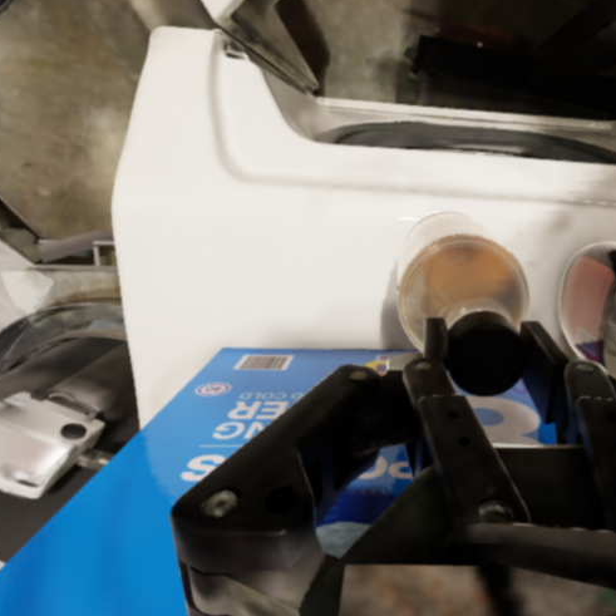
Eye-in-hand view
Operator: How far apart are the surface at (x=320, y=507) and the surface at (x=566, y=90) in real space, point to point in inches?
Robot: Approximately 45.0 in.
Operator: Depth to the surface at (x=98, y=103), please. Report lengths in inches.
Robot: That's 52.2 in.
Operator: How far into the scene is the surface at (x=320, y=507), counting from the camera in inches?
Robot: 4.2 in.
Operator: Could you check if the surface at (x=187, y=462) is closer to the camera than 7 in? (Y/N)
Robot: N
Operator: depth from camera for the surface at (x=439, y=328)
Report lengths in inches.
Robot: It's 5.8 in away.
